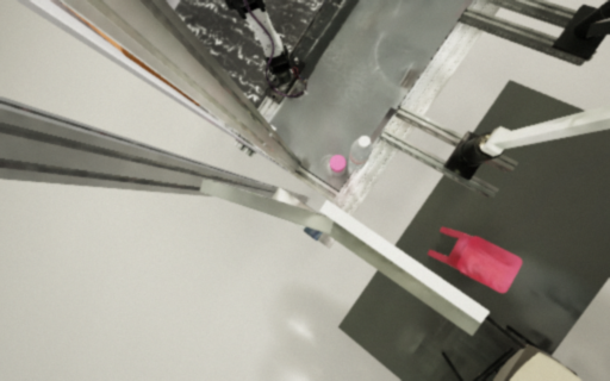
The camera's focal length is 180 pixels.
- Could you tell me how far apart the water bottle @ 359,157 and point 322,95 really are? Tell me briefly.
- Between the water bottle @ 359,157 and point 322,95, the distance is 37.4 cm.
- Point 332,127 is how far from the camera? Tell me briefly.
- The distance between the lens and point 332,127 is 71.6 cm.
- What distance is there between point 7,148 and point 332,127? Tell me briefly.
- The direct distance between point 7,148 and point 332,127 works out to 70.2 cm.
- What is the depth value of point 251,60? Tell me briefly.
- The range from the camera to point 251,60 is 81.5 cm.
